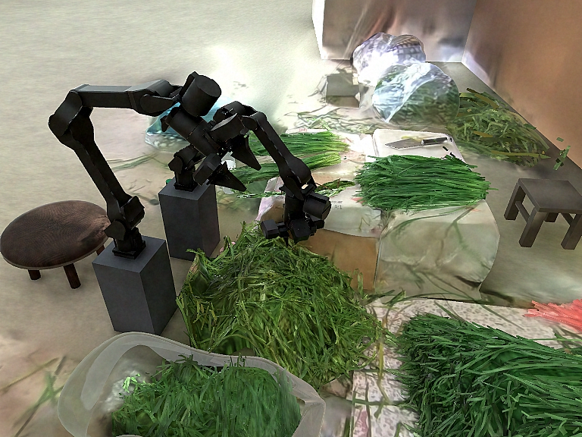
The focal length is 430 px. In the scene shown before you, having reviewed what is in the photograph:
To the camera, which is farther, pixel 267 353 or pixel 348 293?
pixel 348 293

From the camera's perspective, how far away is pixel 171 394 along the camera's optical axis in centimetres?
104.5

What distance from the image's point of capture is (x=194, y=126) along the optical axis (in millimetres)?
855

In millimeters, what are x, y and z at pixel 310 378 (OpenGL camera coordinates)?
(52, -433, -1157)

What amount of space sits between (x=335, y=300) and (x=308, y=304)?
0.129 m

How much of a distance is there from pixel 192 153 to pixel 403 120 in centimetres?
159.7

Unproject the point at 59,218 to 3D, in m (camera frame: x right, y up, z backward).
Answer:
(-0.775, 0.001, -1.427)

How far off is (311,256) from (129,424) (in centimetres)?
67.8

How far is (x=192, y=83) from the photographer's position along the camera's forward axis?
0.805 meters

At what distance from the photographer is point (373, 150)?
169.4 cm

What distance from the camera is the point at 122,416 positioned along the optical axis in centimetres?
106.6

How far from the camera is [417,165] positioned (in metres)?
1.459

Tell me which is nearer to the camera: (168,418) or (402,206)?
(168,418)

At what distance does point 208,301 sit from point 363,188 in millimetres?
627

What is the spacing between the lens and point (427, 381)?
1049mm

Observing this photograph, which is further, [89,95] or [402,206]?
[402,206]

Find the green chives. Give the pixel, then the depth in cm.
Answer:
[195, 414], 102.9 cm

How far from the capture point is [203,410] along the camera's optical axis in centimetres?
103.3
